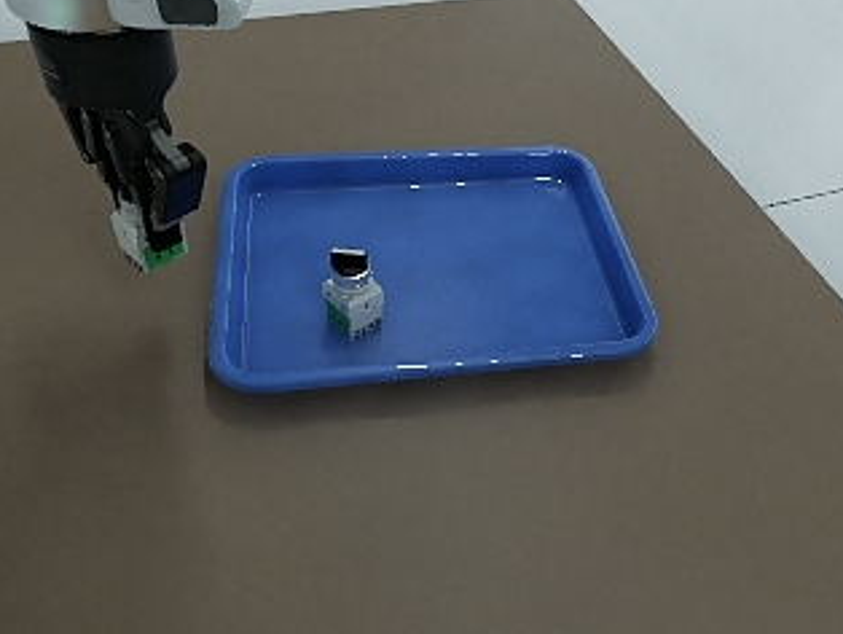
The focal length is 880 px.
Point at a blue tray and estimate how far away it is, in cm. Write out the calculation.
Position in the image: (514, 251)
Edges: (215, 277), (630, 254)
Apparent size = √((630 − 215)² + (277 − 254)²) = 416 px
True size ≈ 33.0 cm
Depth = focal length × true size / apparent size = 880 × 33.0 / 416 = 69.8 cm
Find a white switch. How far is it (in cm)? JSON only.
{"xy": [124, 218], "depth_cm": 59.1}
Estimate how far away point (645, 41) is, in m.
1.094
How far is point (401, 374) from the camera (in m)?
0.614
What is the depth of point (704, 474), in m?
0.614
